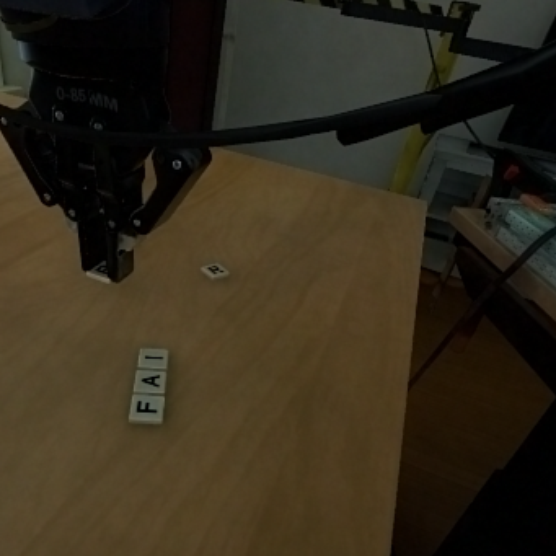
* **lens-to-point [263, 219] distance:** 51.8 cm
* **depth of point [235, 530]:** 20.5 cm
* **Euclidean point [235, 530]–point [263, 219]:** 36.2 cm
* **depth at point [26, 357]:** 26.7 cm
